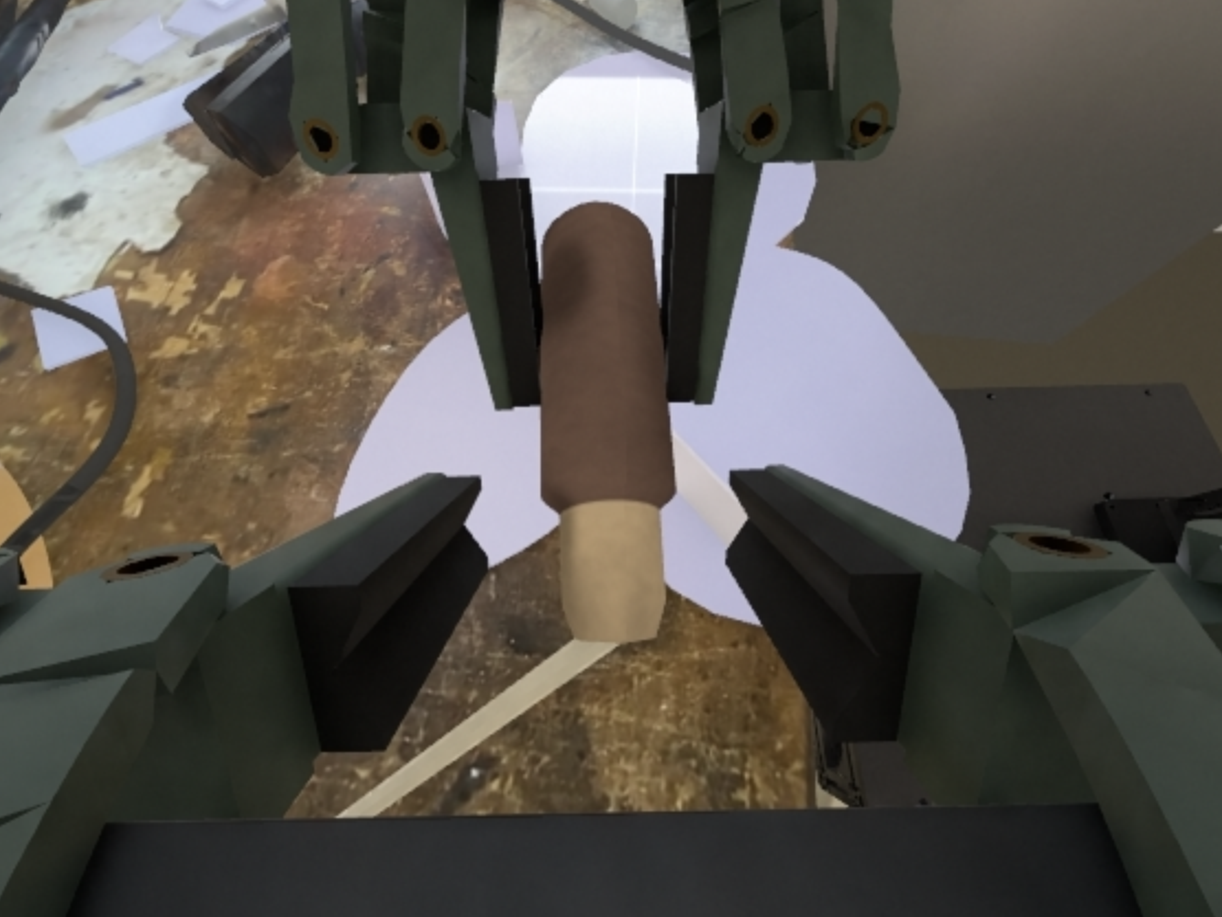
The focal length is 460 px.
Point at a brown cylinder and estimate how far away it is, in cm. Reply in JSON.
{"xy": [587, 348], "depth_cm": 11.1}
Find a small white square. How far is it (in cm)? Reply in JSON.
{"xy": [62, 335], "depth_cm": 30.4}
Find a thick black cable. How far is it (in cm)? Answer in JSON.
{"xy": [36, 528], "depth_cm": 24.6}
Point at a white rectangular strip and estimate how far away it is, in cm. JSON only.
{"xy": [143, 128], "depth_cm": 37.7}
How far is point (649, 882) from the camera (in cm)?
1.9
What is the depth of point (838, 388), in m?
0.278
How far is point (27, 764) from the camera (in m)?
0.020
